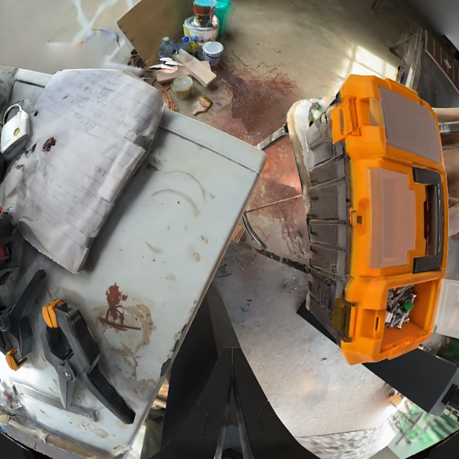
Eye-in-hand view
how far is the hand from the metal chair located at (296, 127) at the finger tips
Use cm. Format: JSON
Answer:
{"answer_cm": 43}
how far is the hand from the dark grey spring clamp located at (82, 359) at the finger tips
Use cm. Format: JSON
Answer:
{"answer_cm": 17}
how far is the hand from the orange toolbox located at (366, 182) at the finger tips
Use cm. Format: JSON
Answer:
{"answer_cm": 25}
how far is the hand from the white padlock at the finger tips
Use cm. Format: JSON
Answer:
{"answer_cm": 31}
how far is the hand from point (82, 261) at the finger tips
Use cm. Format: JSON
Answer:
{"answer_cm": 17}
